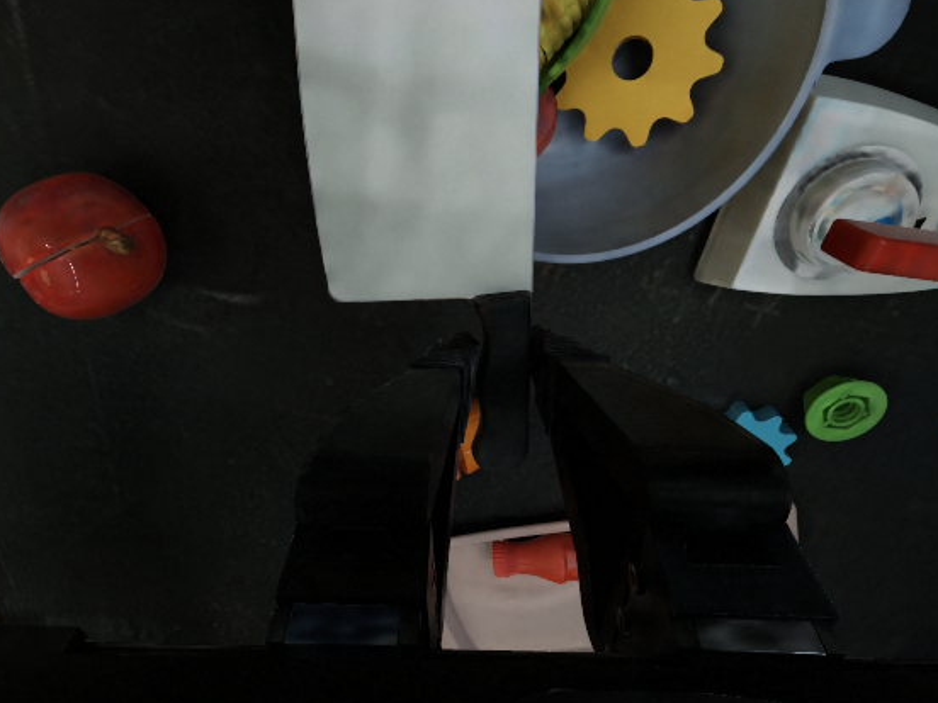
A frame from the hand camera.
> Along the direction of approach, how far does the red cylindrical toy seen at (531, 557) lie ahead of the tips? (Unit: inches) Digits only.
1.7
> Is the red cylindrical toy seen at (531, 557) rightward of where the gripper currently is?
yes
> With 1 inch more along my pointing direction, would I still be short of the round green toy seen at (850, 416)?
yes
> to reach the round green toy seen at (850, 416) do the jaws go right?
yes
